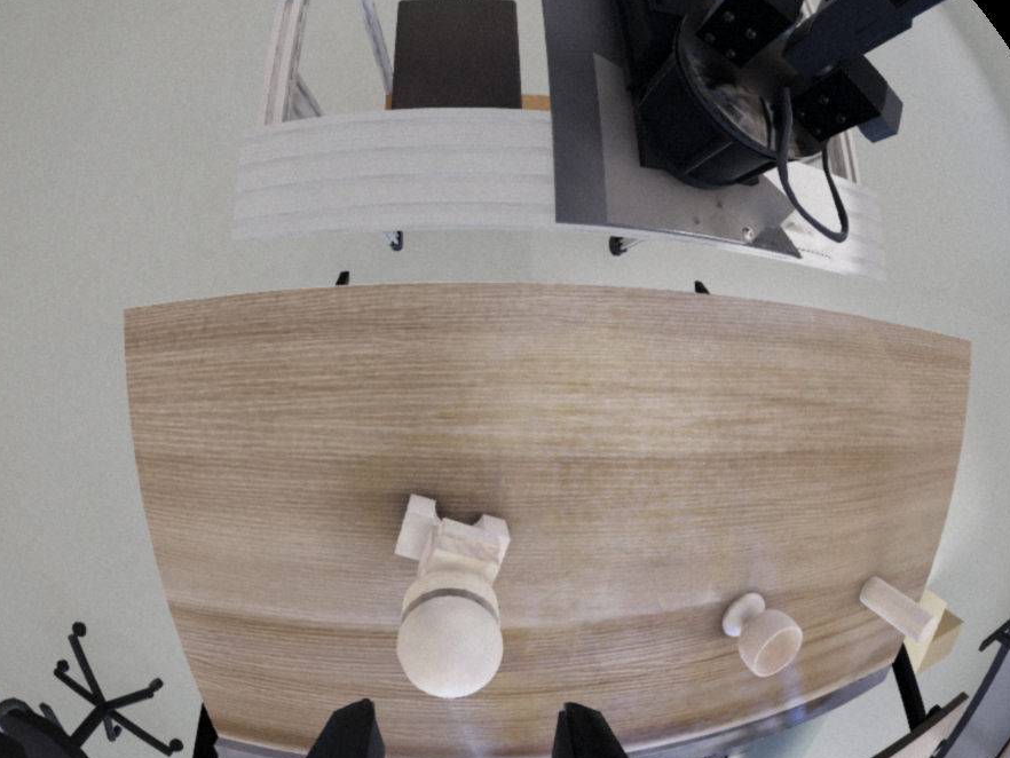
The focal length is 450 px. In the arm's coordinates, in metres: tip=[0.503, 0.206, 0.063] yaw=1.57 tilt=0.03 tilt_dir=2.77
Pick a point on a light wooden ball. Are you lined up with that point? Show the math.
Light wooden ball: at (463, 634)
Spot straight below the gripper: (464, 647)
Offset right in the image ≈ 0.000 m
Offset up in the image ≈ 0.004 m
Image right, in the arm's axes = (cos(yaw), sin(yaw)) = (cos(1.57), sin(1.57)) = (0.001, 1.000)
Image up, in the arm's axes = (-sin(yaw), cos(yaw)) = (-1.000, 0.001)
Move = offset right · image right + offset up · image up = 0.000 · (0.001, 1.000) + 0.004 · (-1.000, 0.001) = (-0.004, 0.000) m
Target = tip + move = (0.503, 0.206) + (-0.004, 0.000) = (0.499, 0.206) m
Distance to move = √((-0.004)² + 0.000²) = 0.004 m
Lined up (within 0.02 m)? 0.004 < 0.02, so yes
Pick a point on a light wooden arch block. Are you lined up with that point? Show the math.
Light wooden arch block: at (409, 542)
Spot straight below the gripper: (464, 647)
Offset right in the image ≈ -0.030 m
Offset up in the image ≈ -0.008 m (measured in the arm's xy plane; from this camera angle, the point appears above the landing spot)
Image right, in the arm's axes = (cos(yaw), sin(yaw)) = (cos(1.57), sin(1.57)) = (0.001, 1.000)
Image up, in the arm's axes = (-sin(yaw), cos(yaw)) = (-1.000, 0.001)
Move = offset right · image right + offset up · image up = -0.030 · (0.001, 1.000) + (-0.008) · (-1.000, 0.001) = (0.008, -0.030) m
Target = tip + move = (0.503, 0.206) + (0.008, -0.030) = (0.511, 0.176) m
Distance to move = √(0.008² + (-0.030)²) = 0.031 m
Lined up (within 0.02 m)? 0.031 ≥ 0.02, so no
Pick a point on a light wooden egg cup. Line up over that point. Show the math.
Light wooden egg cup: at (773, 634)
Spot straight below the gripper: (464, 647)
Offset right in the image ≈ 0.219 m
Offset up in the image ≈ -0.088 m (measured in the arm's xy plane; from this camera angle, the point appears above the landing spot)
Image right, in the arm's axes = (cos(yaw), sin(yaw)) = (cos(1.57), sin(1.57)) = (0.001, 1.000)
Image up, in the arm's axes = (-sin(yaw), cos(yaw)) = (-1.000, 0.001)
Move = offset right · image right + offset up · image up = 0.219 · (0.001, 1.000) + (-0.088) · (-1.000, 0.001) = (0.088, 0.219) m
Target = tip + move = (0.503, 0.206) + (0.088, 0.219) = (0.591, 0.425) m
Distance to move = √(0.088² + 0.219²) = 0.236 m
Lined up before the move (within 0.02 m)? 0.236 ≥ 0.02, so no
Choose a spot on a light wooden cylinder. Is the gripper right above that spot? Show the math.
Light wooden cylinder: at (913, 626)
Spot straight below the gripper: (464, 647)
Offset right in the image ≈ 0.398 m
Offset up in the image ≈ -0.118 m (measured in the arm's xy plane; from this camera angle, the point appears above the landing spot)
Image right, in the arm's axes = (cos(yaw), sin(yaw)) = (cos(1.57), sin(1.57)) = (0.001, 1.000)
Image up, in the arm's axes = (-sin(yaw), cos(yaw)) = (-1.000, 0.001)
Move = offset right · image right + offset up · image up = 0.398 · (0.001, 1.000) + (-0.118) · (-1.000, 0.001) = (0.118, 0.398) m
Target = tip + move = (0.503, 0.206) + (0.118, 0.398) = (0.621, 0.604) m
Distance to move = √(0.118² + 0.398²) = 0.415 m
Lined up (within 0.02 m)? 0.415 ≥ 0.02, so no
